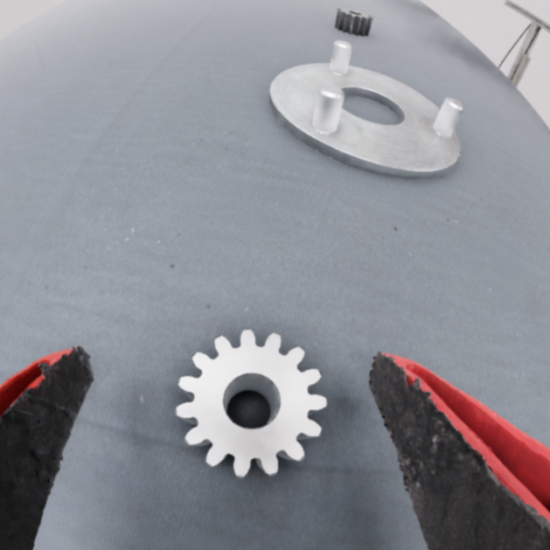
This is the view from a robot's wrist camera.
<question>Is the gripper more to the left than the spot at pixel x=548, y=278 is?
[1] Yes
[2] No</question>
<answer>[1] Yes</answer>
<question>Give the distance from the end effector fingertips to the silver carrier plate at pixel x=318, y=117.
[1] 152 millimetres
[2] 309 millimetres</question>
<answer>[1] 152 millimetres</answer>
<question>Tell me the sideways offset of the spot at pixel x=411, y=335 relative to the end effector.
[1] right by 73 millimetres
[2] left by 73 millimetres</question>
<answer>[1] right by 73 millimetres</answer>
<question>Distance the end effector must still advance to come level with the spot at pixel x=548, y=278?
[1] 27 millimetres
[2] 42 millimetres
[3] 64 millimetres
[4] 100 millimetres</question>
<answer>[3] 64 millimetres</answer>
<question>up or down in the cam view to aim at the spot at pixel x=548, y=278
[1] down
[2] up</question>
<answer>[2] up</answer>
